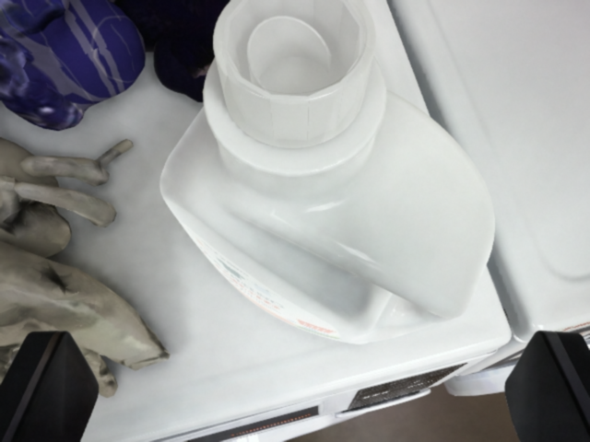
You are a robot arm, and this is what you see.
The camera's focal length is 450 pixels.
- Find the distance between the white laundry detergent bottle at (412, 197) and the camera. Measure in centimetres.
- 17.3 cm
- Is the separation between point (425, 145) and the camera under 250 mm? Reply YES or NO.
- YES
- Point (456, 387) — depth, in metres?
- 0.861 m
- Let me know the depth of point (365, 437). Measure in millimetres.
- 1392 mm
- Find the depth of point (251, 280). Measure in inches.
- 9.6 in
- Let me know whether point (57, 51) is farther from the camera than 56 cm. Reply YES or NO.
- NO
